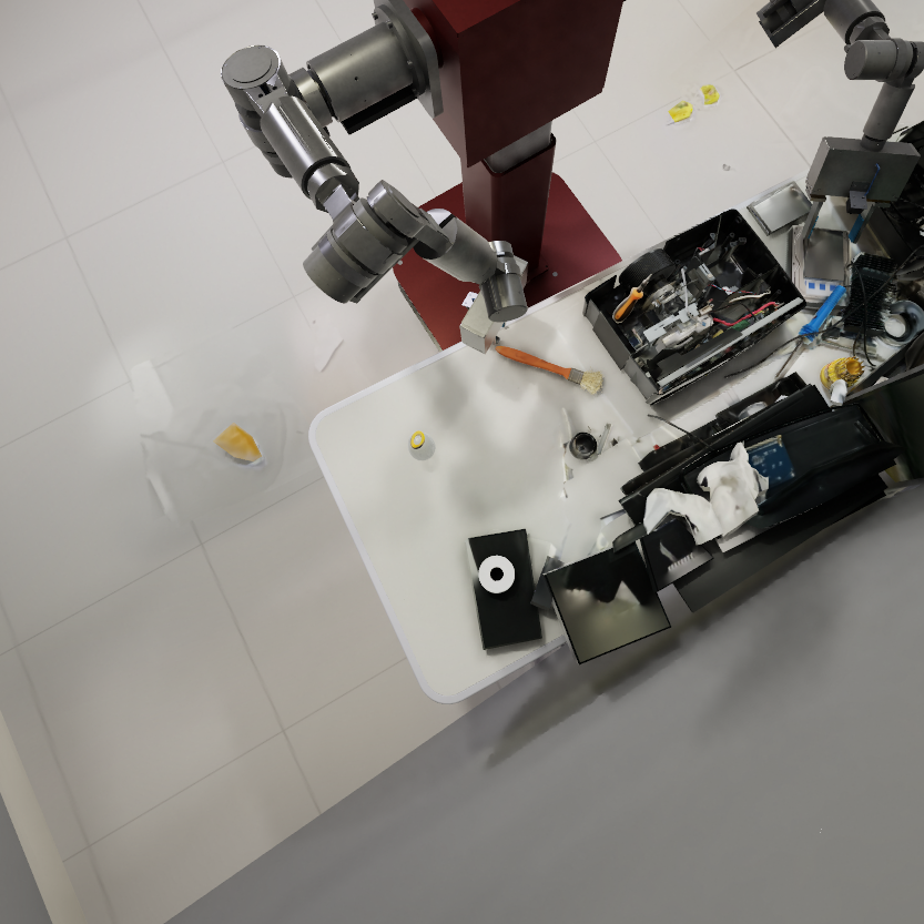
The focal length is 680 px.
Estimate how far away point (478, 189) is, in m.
1.332
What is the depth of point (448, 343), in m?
1.694
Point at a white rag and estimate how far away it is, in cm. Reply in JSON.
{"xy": [737, 497], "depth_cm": 104.3}
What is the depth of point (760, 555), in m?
1.074
